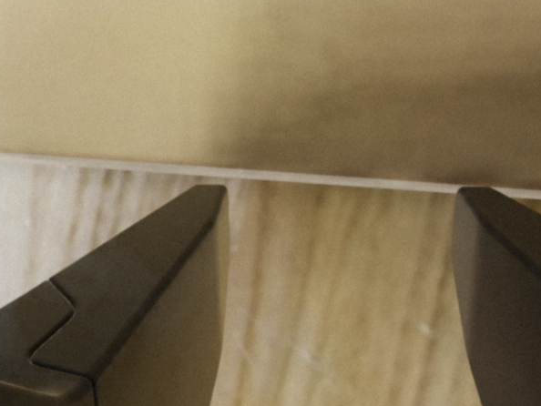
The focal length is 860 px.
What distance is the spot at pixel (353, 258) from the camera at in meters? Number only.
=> 0.189
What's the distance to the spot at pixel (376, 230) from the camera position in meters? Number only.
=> 0.187
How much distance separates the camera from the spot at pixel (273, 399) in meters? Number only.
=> 0.197
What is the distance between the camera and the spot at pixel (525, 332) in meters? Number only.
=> 0.081
